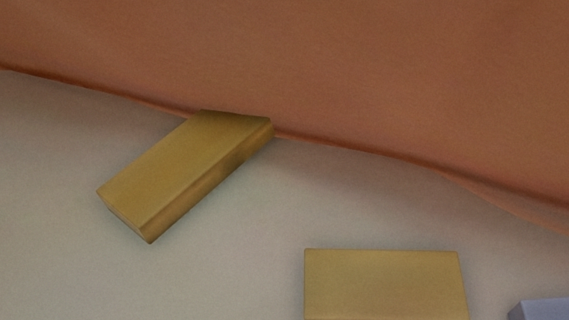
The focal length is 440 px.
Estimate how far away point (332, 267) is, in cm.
16.1
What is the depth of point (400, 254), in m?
0.164
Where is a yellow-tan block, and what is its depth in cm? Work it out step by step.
Location: (391, 280)
Edge pixels: (303, 289), (464, 292)
Apparent size = √((464 − 303)² + (292 − 289)²) = 161 px
Physical size ≈ 5.7 cm
Distance = focal length × physical size ÷ apparent size = 440 × 5.7 ÷ 161 = 15.6 cm
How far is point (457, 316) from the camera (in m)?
0.152
